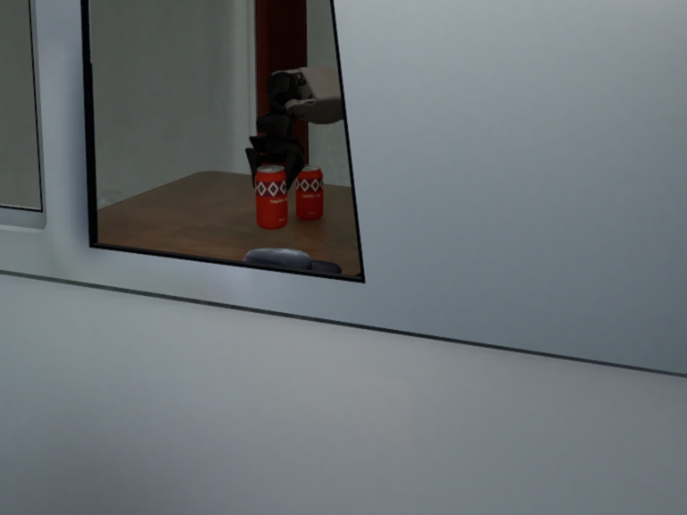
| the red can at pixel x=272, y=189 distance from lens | 4.5 m |
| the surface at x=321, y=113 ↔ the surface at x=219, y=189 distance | 0.9 m |
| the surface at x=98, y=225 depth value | 5.1 m |
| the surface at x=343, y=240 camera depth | 5.0 m |
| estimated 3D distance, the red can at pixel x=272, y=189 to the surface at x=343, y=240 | 0.6 m |
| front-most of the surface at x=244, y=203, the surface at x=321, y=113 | the surface at x=321, y=113 |
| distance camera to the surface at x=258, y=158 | 4.5 m |
